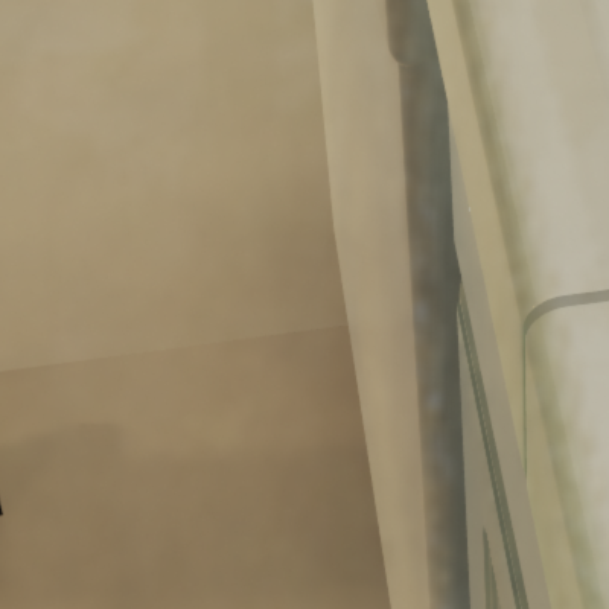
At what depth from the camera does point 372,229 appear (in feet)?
3.290

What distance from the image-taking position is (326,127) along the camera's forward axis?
1.451 meters

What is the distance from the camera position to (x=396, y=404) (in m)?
0.975

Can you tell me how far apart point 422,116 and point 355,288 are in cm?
58.2

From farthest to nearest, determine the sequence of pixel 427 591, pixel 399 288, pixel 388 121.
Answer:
pixel 427 591 > pixel 399 288 > pixel 388 121

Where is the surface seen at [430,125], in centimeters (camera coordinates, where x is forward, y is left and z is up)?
(71.3, -3.8, 5.4)

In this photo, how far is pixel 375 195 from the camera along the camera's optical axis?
3.086 feet

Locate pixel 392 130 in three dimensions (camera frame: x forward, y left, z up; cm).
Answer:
(77.4, -2.9, 5.7)

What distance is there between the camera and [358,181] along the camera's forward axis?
3.553 feet

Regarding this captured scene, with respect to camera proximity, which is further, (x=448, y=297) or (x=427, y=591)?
(x=427, y=591)

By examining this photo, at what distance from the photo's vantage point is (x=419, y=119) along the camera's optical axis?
71.2 cm

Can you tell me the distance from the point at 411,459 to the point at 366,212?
170 mm

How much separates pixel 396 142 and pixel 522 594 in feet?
0.561

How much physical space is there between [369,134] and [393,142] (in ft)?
0.514

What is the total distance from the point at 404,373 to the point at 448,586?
0.271ft

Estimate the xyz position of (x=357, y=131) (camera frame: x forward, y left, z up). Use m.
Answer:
(1.035, -0.023, 0.076)

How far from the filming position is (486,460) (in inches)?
27.41

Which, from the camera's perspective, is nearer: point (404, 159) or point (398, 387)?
point (404, 159)

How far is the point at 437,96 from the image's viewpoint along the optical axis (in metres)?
0.705

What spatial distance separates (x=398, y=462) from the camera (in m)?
1.027

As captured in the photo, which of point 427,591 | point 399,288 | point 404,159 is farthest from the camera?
point 427,591

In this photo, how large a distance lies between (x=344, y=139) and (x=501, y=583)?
1.690 ft

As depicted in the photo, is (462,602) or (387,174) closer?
(387,174)
